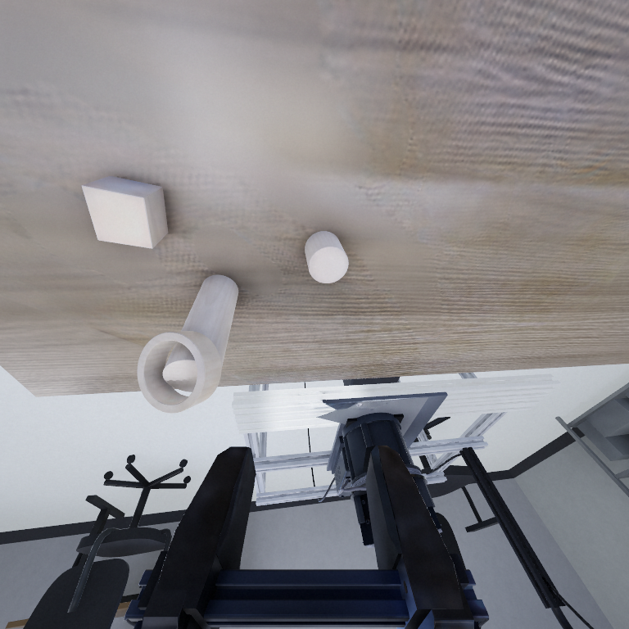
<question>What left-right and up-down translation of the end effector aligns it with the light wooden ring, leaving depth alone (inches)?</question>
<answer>Left by 2.1 inches, up by 1.4 inches</answer>
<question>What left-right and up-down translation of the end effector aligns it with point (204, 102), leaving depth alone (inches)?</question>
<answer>Left by 2.3 inches, up by 6.0 inches</answer>
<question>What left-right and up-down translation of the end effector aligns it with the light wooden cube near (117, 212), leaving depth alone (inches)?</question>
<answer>Left by 4.3 inches, up by 3.8 inches</answer>
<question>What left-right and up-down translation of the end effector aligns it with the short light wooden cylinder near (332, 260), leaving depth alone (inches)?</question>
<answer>Right by 0.6 inches, up by 2.6 inches</answer>
